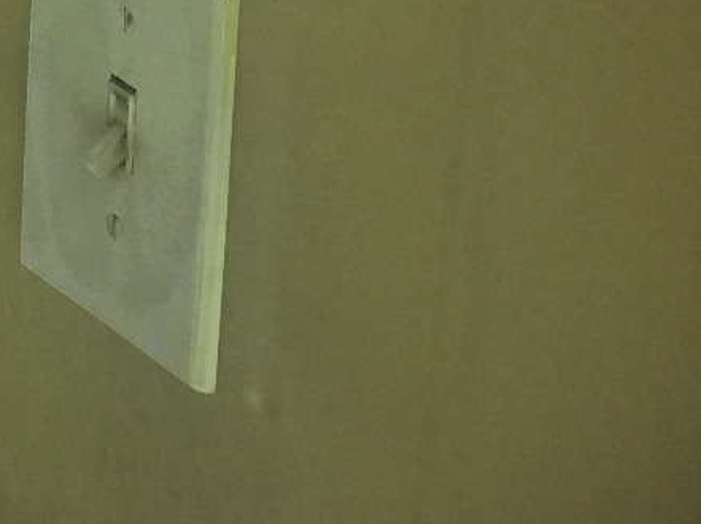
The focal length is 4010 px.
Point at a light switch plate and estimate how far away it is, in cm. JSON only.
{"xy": [134, 226], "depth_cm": 104.7}
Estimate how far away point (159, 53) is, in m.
1.016
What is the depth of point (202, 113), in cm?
100.6
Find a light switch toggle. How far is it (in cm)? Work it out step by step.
Pixel: (108, 148)
Opposite edges: (92, 172), (128, 116)
Size in the image = sqrt((128 - 92)^2 + (172 - 116)^2) = 67 px
Real size ≈ 1.7 cm
Depth = focal length * real size / size in the image = 4010 * 1.7 / 67 = 101.7 cm
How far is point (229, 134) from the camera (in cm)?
100.8
